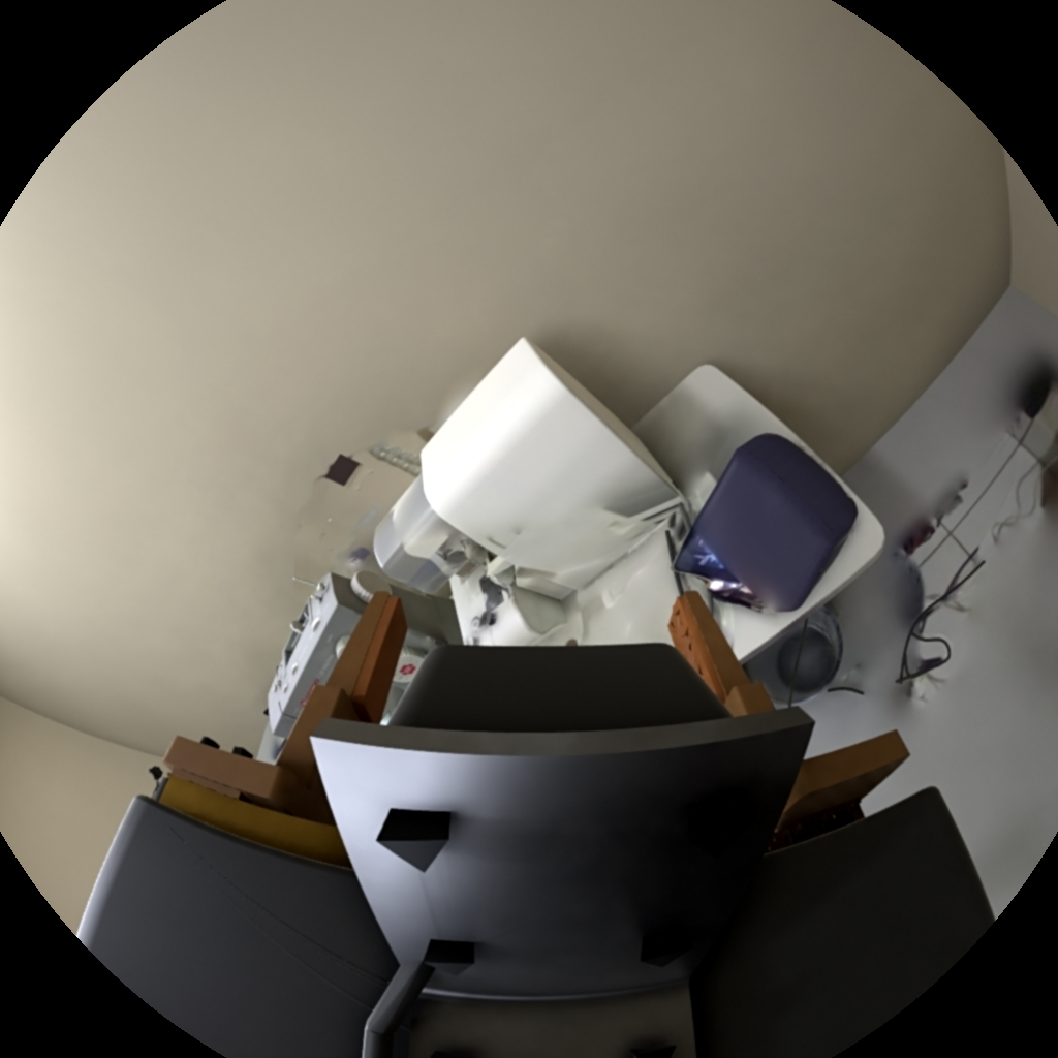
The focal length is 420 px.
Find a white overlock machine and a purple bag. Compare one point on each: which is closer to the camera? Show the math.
White overlock machine: at (487, 500), depth ≈ 47.6 cm
Purple bag: at (771, 499), depth ≈ 41.2 cm
Comparison: 41.2 < 47.6
Answer: purple bag
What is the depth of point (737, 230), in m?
0.471
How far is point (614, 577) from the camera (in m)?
0.602
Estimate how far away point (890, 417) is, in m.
0.890
